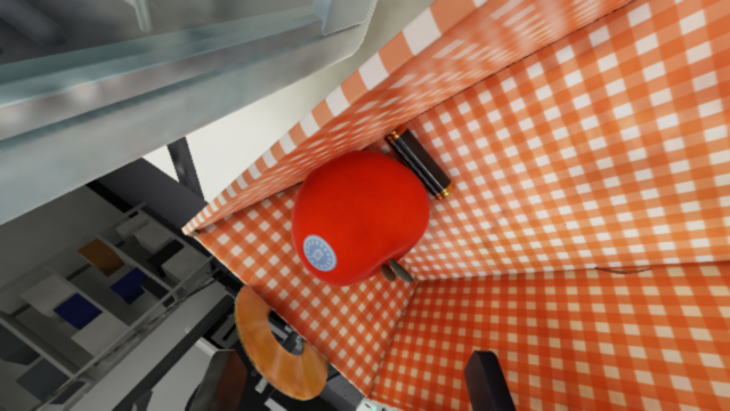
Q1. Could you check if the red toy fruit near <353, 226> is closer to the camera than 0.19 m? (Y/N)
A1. Y

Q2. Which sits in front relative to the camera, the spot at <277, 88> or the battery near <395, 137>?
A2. The spot at <277, 88>

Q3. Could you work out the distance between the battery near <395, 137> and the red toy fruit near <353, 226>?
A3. Around 0.057 m

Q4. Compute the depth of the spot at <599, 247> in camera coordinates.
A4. Around 0.147 m

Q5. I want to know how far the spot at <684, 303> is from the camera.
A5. Around 0.123 m

